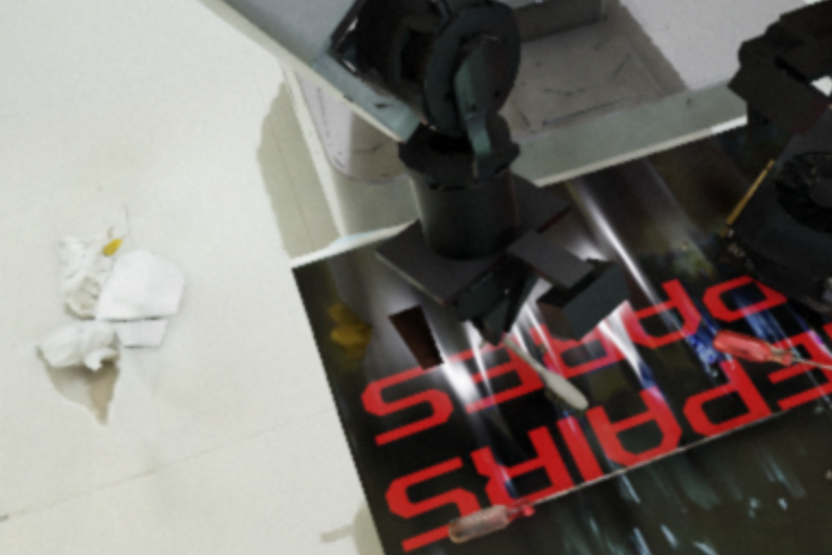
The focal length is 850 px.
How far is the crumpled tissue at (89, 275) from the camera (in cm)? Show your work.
Actual size ≈ 5.6 cm
Edges: (61, 278), (108, 274)
Apparent size = √((108 - 61)² + (278 - 274)²) = 47 px
Depth = focal length · actual size / apparent size = 850 · 5.6 / 47 = 101.3 cm
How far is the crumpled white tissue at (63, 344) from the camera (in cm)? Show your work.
Actual size ≈ 8.4 cm
Edges: (32, 344), (108, 344)
Apparent size = 108 - 32 = 76 px
Depth = focal length · actual size / apparent size = 850 · 8.4 / 76 = 93.9 cm
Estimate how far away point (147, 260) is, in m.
1.005
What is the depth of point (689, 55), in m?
0.800
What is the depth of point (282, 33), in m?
0.375
